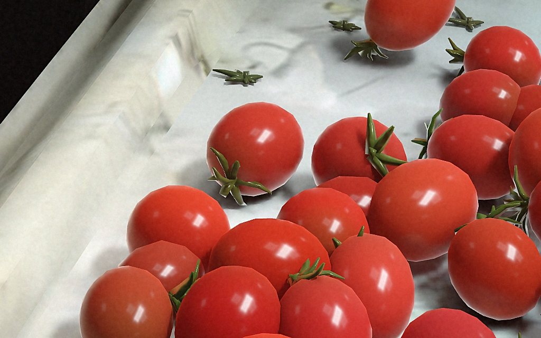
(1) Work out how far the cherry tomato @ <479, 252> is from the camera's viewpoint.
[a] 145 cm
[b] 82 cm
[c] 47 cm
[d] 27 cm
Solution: [c] 47 cm
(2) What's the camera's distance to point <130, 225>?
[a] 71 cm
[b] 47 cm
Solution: [b] 47 cm
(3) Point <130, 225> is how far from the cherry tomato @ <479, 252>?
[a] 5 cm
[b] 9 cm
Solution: [b] 9 cm
